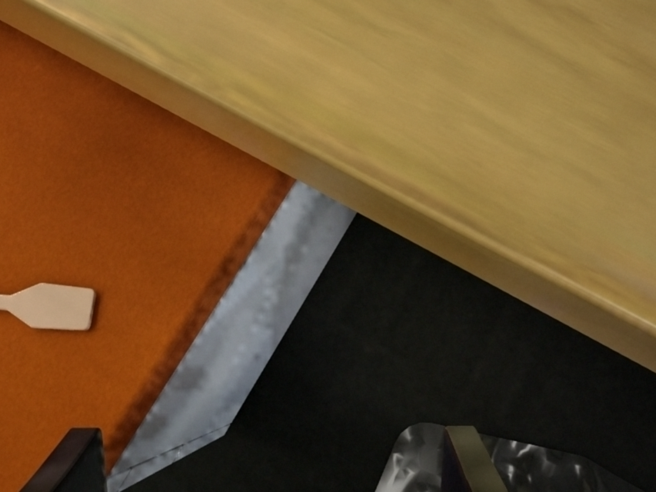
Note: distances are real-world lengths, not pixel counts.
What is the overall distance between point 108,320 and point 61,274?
37 millimetres

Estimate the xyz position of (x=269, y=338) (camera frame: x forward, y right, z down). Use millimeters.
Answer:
(662, -71, 113)

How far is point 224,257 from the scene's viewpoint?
0.297 m

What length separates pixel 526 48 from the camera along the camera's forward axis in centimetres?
15.6

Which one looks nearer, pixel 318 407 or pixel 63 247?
pixel 63 247

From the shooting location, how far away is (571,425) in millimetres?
817

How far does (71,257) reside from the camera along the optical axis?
0.293 metres

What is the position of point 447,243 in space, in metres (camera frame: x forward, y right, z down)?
(0.154, 0.034, -0.001)

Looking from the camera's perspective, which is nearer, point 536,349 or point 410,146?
point 410,146

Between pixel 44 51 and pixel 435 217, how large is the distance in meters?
0.292

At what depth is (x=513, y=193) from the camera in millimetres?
144

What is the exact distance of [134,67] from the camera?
158 millimetres

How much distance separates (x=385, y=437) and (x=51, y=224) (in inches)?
24.84

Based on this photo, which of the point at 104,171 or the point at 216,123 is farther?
the point at 104,171

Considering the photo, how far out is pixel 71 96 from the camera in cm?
31.8

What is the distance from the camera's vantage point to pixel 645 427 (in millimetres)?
820

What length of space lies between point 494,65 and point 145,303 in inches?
8.40
